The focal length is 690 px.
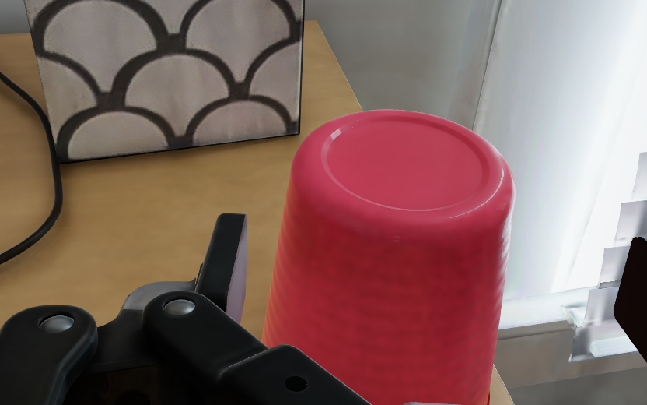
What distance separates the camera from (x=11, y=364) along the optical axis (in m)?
0.095

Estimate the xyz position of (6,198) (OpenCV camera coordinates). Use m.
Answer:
(-0.132, -0.001, 0.282)

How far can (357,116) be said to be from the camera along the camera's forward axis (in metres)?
0.186

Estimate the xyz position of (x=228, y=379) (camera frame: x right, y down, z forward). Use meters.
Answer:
(-0.013, 0.024, 0.091)

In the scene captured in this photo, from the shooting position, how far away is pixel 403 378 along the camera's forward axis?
0.566 feet

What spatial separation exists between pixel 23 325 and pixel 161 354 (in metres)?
0.021

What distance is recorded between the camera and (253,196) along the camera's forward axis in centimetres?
29.3

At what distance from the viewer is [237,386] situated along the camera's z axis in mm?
90

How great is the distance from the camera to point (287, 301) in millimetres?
180

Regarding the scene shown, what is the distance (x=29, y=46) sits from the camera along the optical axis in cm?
39.3

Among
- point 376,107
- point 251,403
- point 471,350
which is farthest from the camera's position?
point 376,107

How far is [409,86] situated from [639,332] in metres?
0.403

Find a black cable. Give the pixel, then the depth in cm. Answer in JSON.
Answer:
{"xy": [41, 233], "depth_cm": 25.6}

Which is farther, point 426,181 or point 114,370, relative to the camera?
point 426,181

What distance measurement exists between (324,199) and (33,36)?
0.556ft

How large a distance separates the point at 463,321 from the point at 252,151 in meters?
0.174

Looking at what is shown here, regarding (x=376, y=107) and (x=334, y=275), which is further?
(x=376, y=107)

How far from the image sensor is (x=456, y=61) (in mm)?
532
